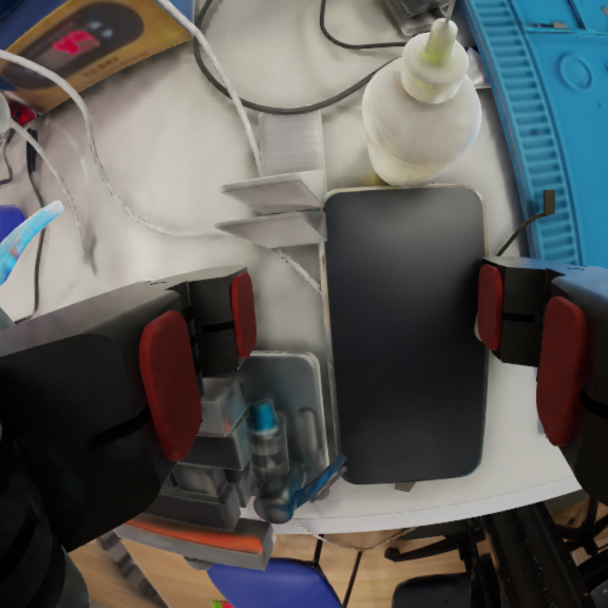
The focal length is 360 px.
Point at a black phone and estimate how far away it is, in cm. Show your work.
Location: (379, 235)
Edge pixels: (325, 337), (473, 330)
Apparent size = sqrt((473 - 325)^2 + (337 - 330)^2) = 148 px
Physical size: about 7.6 cm
Distance from the camera = focal length * physical size / apparent size = 360 * 7.6 / 148 = 18.5 cm
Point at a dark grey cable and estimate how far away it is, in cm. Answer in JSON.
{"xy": [257, 108], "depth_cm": 16.0}
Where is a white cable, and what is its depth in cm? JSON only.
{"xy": [216, 65], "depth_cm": 12.9}
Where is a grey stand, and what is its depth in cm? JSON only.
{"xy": [288, 197], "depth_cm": 14.4}
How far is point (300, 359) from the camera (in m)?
0.189
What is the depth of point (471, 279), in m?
0.173
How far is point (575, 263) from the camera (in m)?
0.165
